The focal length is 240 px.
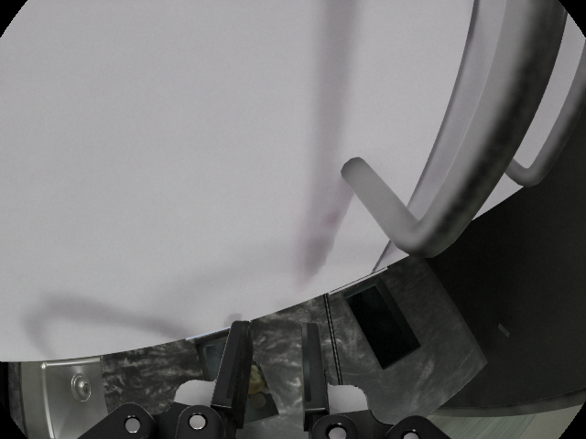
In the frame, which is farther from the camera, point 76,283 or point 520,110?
point 76,283

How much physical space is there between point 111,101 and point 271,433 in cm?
60.9

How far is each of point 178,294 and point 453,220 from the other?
0.087 metres

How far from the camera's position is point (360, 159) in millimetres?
60

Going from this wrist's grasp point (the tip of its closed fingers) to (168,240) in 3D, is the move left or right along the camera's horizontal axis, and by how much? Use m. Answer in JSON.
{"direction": "left", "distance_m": 0.026}

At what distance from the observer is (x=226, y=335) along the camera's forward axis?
533mm

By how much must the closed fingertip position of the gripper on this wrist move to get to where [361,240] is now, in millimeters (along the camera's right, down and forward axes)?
(36, -38, 13)

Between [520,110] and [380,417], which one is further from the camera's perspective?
[380,417]

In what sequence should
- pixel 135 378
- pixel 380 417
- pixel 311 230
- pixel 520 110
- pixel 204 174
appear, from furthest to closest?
pixel 135 378
pixel 380 417
pixel 311 230
pixel 204 174
pixel 520 110

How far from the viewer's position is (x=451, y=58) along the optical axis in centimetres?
4.4

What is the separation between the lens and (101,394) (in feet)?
1.528

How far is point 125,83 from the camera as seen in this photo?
0.027m

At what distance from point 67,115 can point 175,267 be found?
0.173ft

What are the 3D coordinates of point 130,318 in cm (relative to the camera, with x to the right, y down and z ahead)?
(-7.0, 4.3, 7.9)

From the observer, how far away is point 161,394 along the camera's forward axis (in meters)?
0.414

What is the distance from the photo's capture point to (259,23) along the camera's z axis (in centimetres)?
2.9

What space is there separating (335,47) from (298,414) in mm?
602

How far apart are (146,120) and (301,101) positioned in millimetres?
29

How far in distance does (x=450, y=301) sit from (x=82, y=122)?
78.1 cm

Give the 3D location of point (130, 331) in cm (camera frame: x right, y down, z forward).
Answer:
(-7.9, 5.5, 8.8)

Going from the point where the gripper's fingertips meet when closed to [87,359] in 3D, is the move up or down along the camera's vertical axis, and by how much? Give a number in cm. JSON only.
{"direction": "down", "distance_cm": 47.1}

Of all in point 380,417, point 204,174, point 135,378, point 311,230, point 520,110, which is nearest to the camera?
point 520,110

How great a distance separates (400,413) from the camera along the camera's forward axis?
389mm

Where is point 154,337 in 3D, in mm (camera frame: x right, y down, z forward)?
(-74, 63, 101)

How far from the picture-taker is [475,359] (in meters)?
0.443

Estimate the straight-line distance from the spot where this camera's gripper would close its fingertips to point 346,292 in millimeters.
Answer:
563

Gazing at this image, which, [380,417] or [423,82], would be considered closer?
[423,82]
